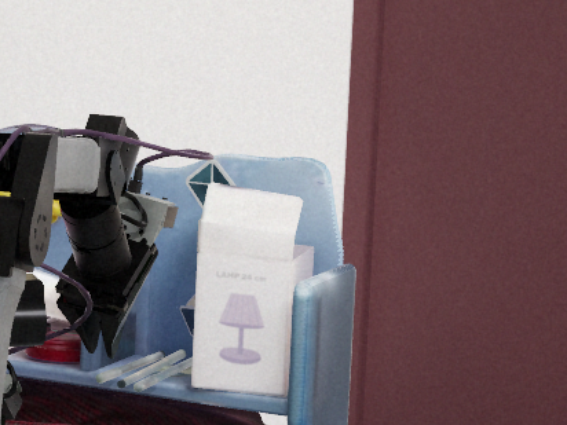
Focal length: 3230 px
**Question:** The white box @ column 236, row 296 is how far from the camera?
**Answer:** around 3.37 m

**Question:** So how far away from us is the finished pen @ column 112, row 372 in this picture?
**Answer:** around 3.41 m

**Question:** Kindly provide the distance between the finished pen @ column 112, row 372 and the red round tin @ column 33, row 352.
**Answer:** around 0.12 m

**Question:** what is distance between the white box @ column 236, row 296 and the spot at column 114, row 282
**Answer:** around 0.13 m

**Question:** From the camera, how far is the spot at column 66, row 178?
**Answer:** around 3.11 m

